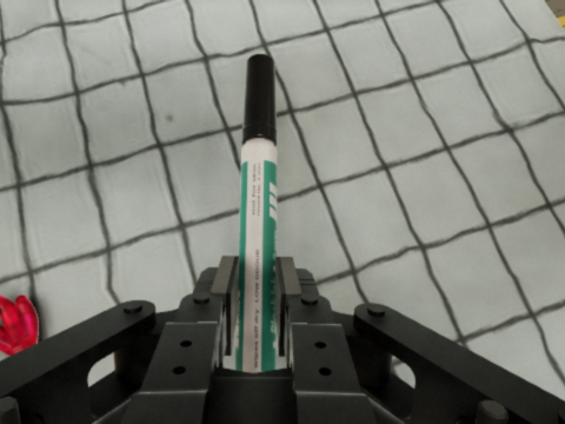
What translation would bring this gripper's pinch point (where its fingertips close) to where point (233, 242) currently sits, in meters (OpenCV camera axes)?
(-0.015, -0.014, 0.047)

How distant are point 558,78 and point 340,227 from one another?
6.49 inches

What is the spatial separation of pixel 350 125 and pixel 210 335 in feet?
0.54

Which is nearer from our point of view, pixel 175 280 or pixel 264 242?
pixel 264 242

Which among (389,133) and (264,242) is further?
(389,133)

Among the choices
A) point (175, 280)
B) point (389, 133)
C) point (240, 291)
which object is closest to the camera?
point (240, 291)

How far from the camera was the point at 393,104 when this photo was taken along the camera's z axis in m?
0.23

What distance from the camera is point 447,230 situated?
0.679 ft

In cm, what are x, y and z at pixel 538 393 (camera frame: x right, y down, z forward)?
(5.1, 3.6, 7.9)

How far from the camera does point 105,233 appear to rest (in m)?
0.20

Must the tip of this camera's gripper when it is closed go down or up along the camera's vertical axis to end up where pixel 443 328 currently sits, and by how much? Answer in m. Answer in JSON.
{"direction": "down", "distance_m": 0.028}

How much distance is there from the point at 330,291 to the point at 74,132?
0.16m

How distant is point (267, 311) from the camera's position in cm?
14.9

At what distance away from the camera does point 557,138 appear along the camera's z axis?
0.741 ft

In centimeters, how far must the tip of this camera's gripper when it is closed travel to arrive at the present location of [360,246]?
7.2

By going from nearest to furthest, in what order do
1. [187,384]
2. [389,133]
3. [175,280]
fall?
[187,384] < [175,280] < [389,133]

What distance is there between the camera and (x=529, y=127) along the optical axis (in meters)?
0.23

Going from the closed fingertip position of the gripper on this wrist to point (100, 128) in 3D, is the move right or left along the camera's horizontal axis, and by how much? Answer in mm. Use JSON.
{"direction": "left", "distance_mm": 92}

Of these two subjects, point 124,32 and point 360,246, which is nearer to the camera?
point 360,246

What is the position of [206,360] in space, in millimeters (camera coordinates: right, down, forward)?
(-15, 30, 77)

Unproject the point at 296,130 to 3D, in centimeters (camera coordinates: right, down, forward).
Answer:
(0.8, -4.6, 22.0)

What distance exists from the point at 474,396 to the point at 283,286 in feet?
0.20

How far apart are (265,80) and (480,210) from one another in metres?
0.13

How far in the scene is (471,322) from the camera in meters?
0.19

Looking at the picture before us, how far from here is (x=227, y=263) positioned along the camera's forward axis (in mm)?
145

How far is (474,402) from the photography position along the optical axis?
0.08 m

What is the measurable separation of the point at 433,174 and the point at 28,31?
0.822 ft
